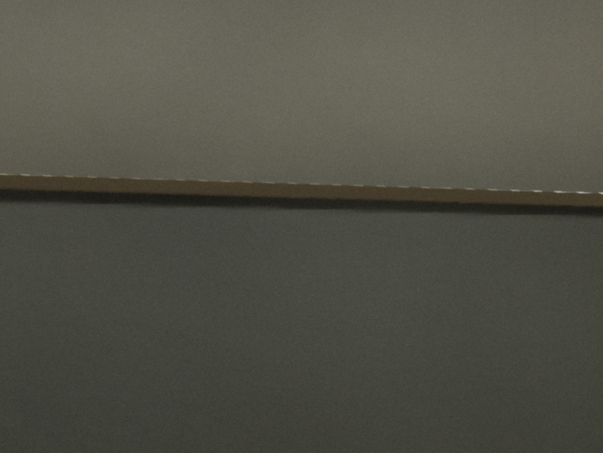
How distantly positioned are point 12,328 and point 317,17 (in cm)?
27.8

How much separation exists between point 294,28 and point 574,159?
19.1cm

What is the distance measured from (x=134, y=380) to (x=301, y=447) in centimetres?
11.5

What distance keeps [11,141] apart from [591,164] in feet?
1.186

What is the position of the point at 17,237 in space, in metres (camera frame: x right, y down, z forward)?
(-0.183, 0.007, 0.518)

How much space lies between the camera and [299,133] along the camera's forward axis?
0.496 metres

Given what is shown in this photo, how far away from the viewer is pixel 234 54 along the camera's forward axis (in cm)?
49.7

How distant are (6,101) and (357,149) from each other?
0.223m

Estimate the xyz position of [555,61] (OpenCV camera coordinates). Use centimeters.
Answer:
(15.6, -10.1, 48.5)

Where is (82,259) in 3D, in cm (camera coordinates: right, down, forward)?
(-14.1, 2.1, 51.5)

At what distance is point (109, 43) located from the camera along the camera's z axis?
50.2 centimetres

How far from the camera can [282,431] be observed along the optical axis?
1.670ft

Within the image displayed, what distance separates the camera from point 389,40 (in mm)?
491

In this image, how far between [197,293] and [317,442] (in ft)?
0.401

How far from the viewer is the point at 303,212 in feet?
1.653

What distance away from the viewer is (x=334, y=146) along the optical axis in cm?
49.5

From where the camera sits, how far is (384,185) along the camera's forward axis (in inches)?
19.44

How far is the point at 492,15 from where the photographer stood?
0.487 metres
